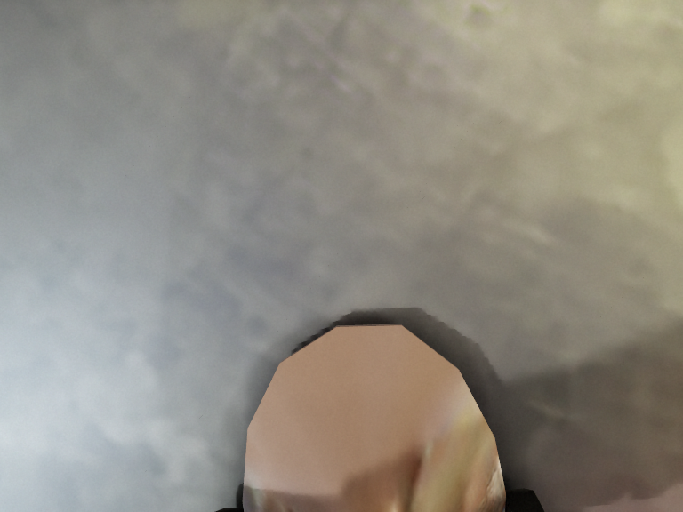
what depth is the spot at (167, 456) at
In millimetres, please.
The spot at (167, 456) sits about 168 mm away.
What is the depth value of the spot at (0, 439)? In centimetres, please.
About 16.7 cm.
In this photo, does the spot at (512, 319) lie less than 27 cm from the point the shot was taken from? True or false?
True.
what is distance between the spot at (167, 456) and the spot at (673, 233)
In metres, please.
approx 0.153 m
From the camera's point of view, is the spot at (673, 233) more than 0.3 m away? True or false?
False.
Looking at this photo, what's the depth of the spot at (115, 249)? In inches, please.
6.3 in from the camera.
